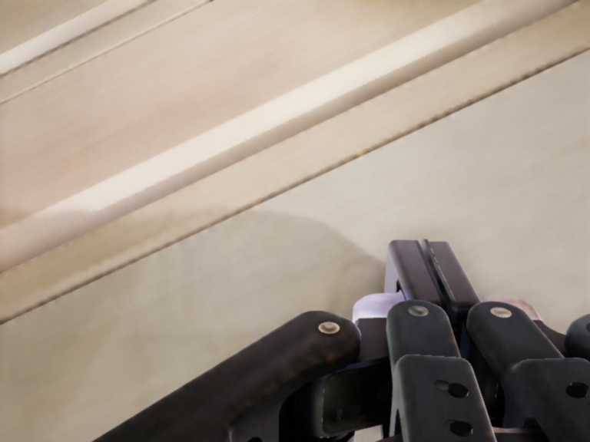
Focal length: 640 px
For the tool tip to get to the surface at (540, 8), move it 6.1 cm right, 6.1 cm up and 10.7 cm forward.
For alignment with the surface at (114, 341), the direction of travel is left.
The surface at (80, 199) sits 15.0 cm from the gripper's fingertips.
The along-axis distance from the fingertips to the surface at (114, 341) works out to 2.1 cm.
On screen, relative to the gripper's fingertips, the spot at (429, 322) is lower.
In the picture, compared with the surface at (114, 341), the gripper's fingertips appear higher.
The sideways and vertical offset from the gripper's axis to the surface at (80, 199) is 12.0 cm left and 1.2 cm down.
